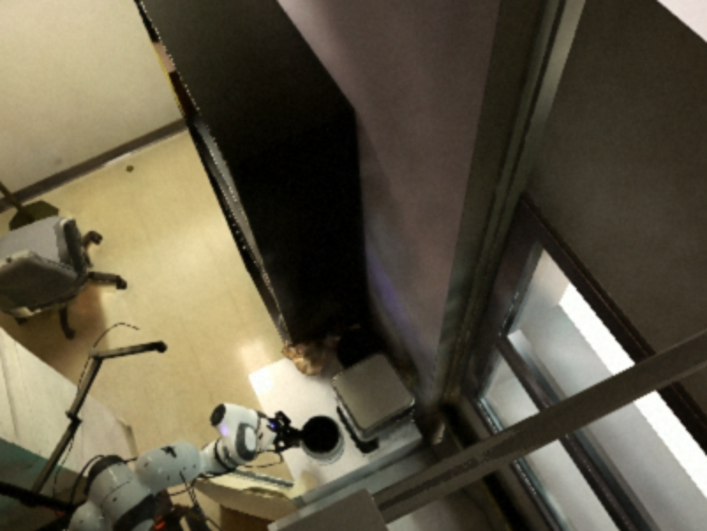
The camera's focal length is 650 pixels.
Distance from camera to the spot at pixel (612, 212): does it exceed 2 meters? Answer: no
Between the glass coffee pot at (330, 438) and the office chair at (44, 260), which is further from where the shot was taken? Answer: the office chair
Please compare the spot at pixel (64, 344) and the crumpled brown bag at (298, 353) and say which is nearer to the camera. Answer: the crumpled brown bag at (298, 353)
